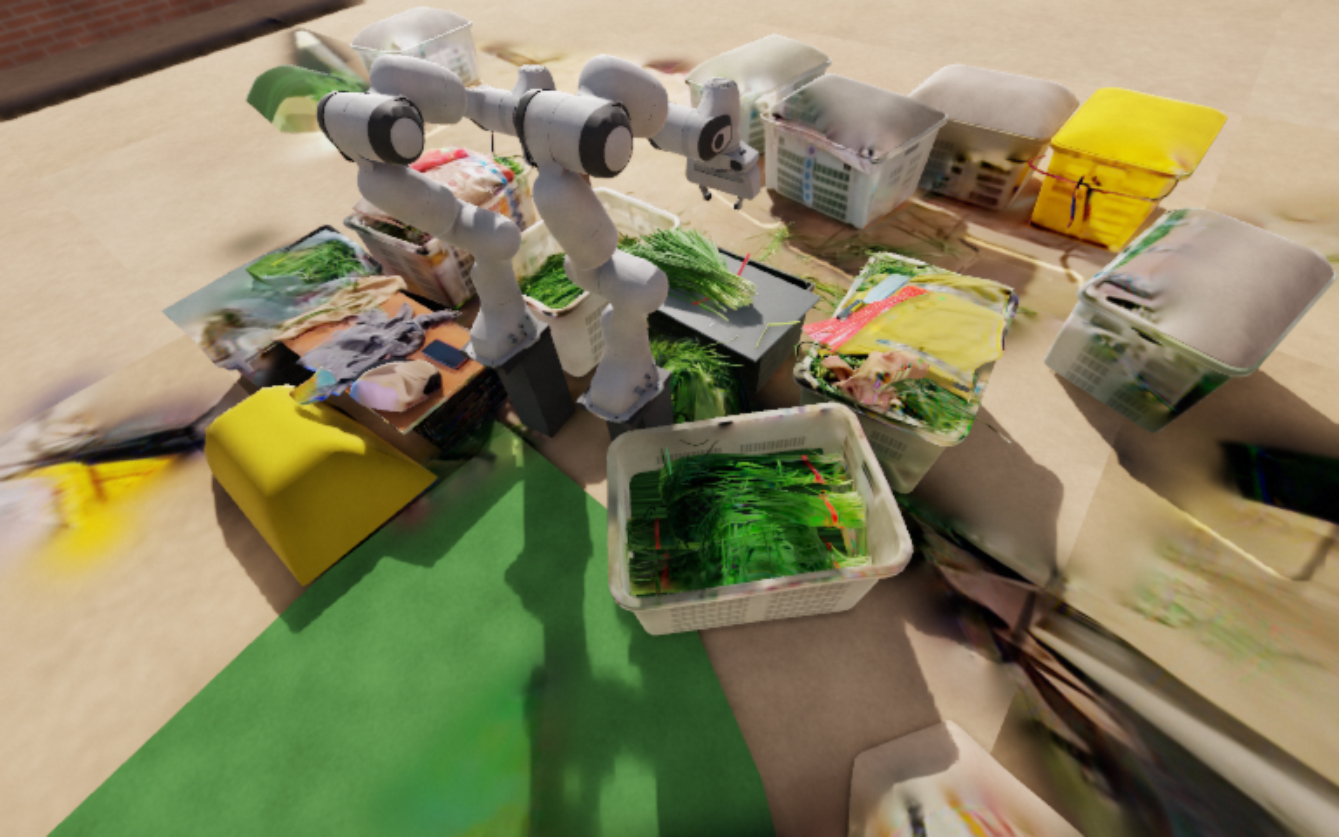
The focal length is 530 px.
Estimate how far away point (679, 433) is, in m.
1.413
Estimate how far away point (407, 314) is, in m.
1.885
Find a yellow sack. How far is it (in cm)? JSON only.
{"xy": [977, 323], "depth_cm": 150.4}
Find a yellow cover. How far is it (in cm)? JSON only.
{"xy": [1142, 142], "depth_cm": 201.7}
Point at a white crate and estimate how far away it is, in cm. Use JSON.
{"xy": [740, 436], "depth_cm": 145.6}
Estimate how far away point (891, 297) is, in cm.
159.3
